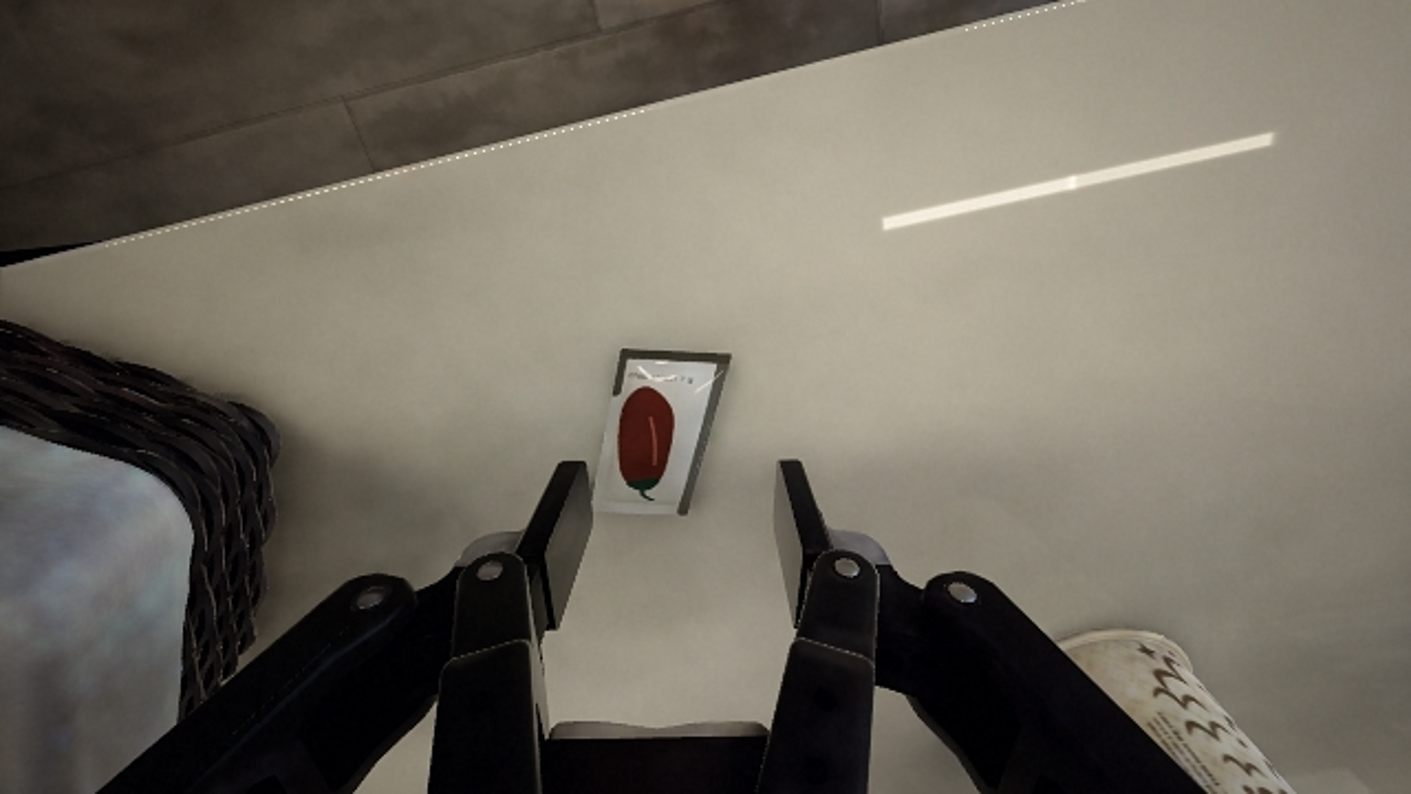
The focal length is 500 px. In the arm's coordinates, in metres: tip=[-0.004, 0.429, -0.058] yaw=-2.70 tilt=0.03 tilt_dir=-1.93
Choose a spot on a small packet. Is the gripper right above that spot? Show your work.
Small packet: at (669, 417)
Going straight down, the gripper lands at: (683, 435)
Gap right in the image ≈ -0.005 m
Gap up in the image ≈ 0.007 m
Image right, in the arm's axes = (cos(yaw), sin(yaw)) = (cos(-2.70), sin(-2.70)) = (-0.904, -0.427)
Image up, in the arm's axes = (-sin(yaw), cos(yaw)) = (0.427, -0.904)
Move = gap right * image right + gap up * image up = -0.005 * (-0.904, -0.427) + 0.007 * (0.427, -0.904) = (0.008, -0.004) m
Target = tip + move = (-0.004, 0.429) + (0.008, -0.004) = (0.004, 0.425) m
Distance to move = sqrt(0.008^2 + (-0.004)^2) = 0.009 m
Lined up (within 0.02 m)? 0.009 < 0.02, so yes
